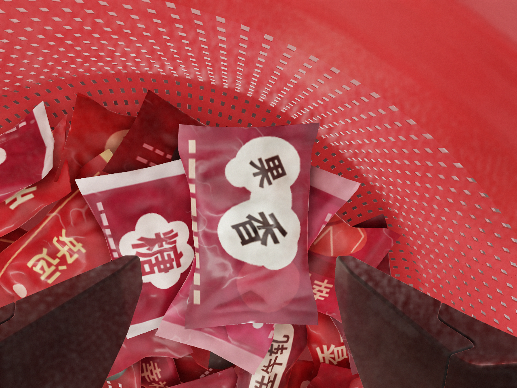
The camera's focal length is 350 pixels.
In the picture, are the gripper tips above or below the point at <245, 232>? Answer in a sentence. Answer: The gripper tips appear below the point at <245, 232> in the picture.
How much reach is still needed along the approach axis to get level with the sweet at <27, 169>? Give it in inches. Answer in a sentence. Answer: Depth-wise, along the approach, the sweet at <27, 169> lies in front of the fingers by 1.9 in.
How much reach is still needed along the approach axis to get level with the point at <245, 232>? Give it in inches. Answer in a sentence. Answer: Depth-wise, along the approach, the point at <245, 232> lies in front of the fingers by 1.3 in.
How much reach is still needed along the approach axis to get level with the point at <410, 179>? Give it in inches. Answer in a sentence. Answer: Depth-wise, along the approach, the point at <410, 179> lies in front of the fingers by 1.2 in.
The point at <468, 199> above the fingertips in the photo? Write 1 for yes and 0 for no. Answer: 1.
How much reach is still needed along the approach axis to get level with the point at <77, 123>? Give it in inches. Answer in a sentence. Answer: Depth-wise, along the approach, the point at <77, 123> lies in front of the fingers by 2.2 in.
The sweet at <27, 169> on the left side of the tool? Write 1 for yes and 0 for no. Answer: 1
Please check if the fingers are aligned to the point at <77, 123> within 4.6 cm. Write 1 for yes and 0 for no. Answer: 0
